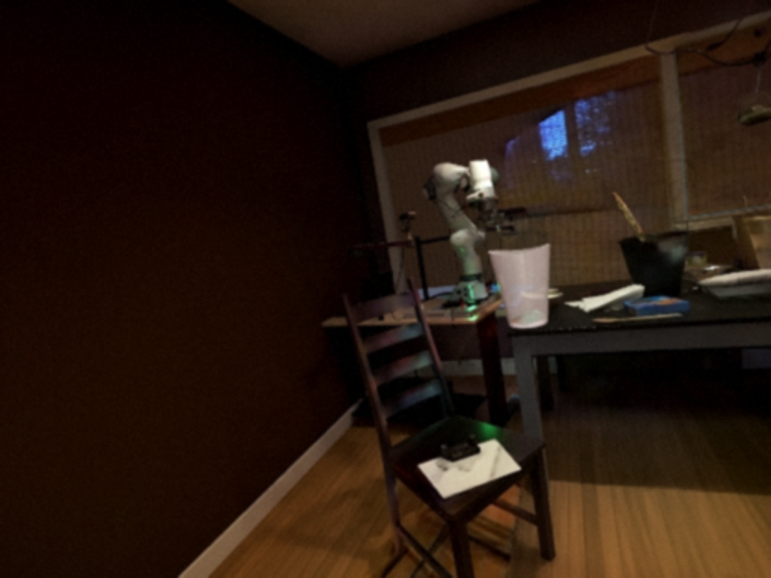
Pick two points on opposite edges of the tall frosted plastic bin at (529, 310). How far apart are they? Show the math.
Physical size ≈ 19.8 cm
Edge pixels: (500, 291), (549, 284)
Size in the image = sqrt((549 - 500)^2 + (291 - 284)^2) = 49 px
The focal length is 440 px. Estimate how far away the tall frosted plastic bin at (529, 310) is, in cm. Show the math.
Distance = focal length * physical size / size in the image = 440 * 19.8 / 49 = 177.8 cm
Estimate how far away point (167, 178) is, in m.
1.820
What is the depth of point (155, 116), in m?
1.796
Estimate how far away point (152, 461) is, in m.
1.628
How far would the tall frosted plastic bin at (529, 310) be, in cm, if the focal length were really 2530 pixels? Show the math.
Distance = focal length * physical size / size in the image = 2530 * 19.8 / 49 = 1022.3 cm
